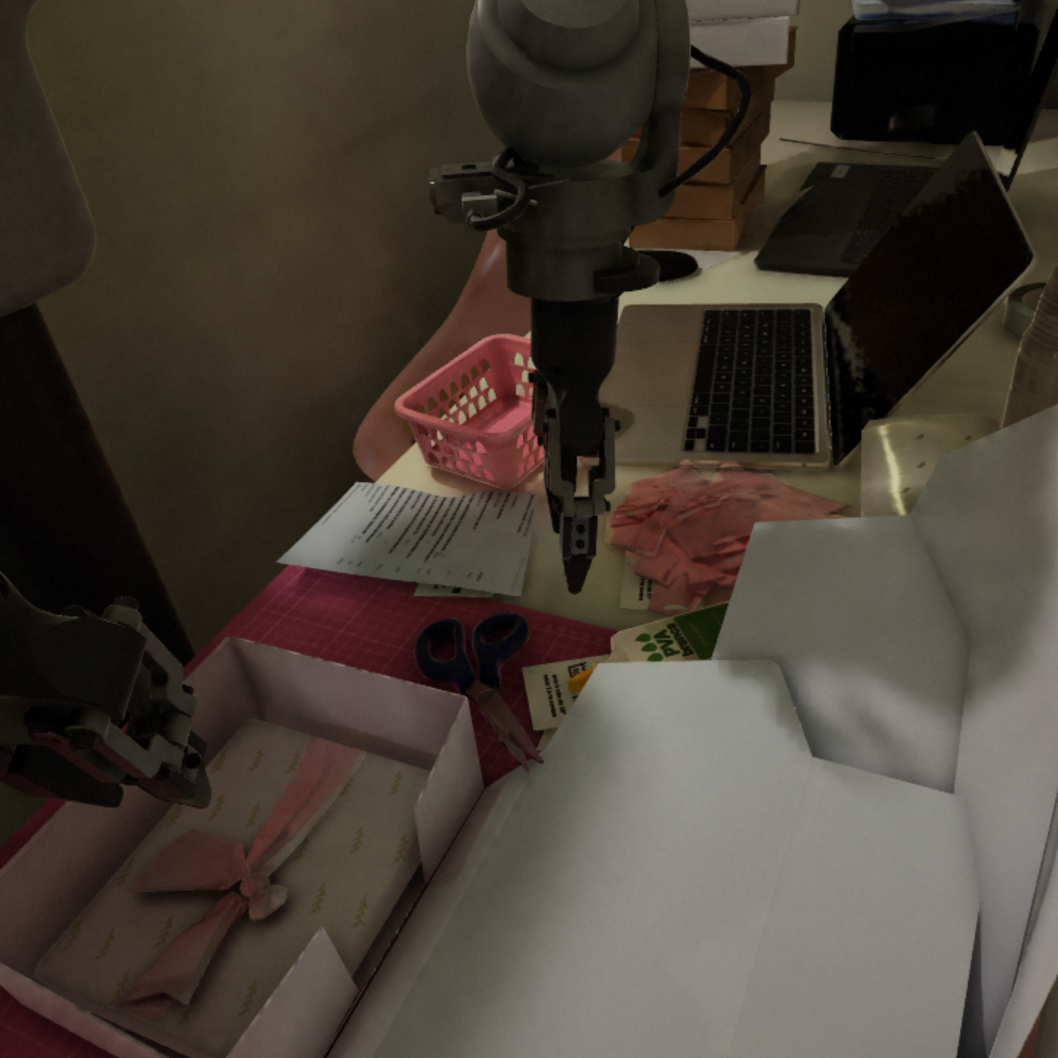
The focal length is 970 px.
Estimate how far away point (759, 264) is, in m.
1.13
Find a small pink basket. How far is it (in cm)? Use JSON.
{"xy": [506, 456], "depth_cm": 79.8}
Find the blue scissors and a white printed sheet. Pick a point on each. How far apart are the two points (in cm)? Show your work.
Blue scissors: pixel (453, 672), depth ≈ 61.2 cm
White printed sheet: pixel (373, 545), depth ≈ 76.1 cm
Difference in the image plane ≈ 11.6 cm
Depth difference = 76.1 - 61.2 = 14.9 cm
Straight-line distance = √(difference in the image plane² + depth difference²) = √(11.6² + 14.9²) = 18.9 cm
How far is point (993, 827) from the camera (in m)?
0.40
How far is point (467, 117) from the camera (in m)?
1.70
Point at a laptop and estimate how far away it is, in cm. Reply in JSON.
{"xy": [778, 410], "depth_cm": 87.5}
